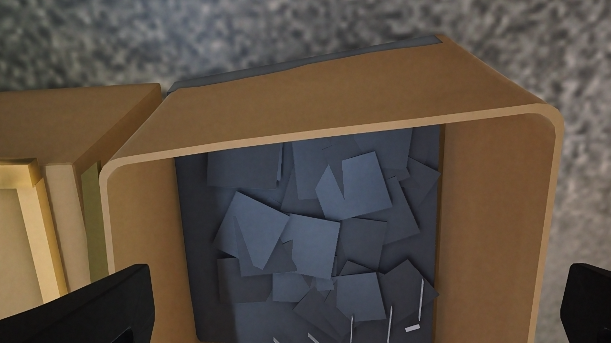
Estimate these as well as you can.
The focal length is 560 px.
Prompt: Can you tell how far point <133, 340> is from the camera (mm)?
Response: 108

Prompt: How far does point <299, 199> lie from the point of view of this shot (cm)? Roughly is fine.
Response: 64

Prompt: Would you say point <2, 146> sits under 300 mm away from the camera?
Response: no

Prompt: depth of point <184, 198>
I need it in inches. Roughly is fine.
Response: 25

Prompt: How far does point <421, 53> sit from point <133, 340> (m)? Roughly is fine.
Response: 0.48

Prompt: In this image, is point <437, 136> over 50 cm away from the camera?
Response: yes

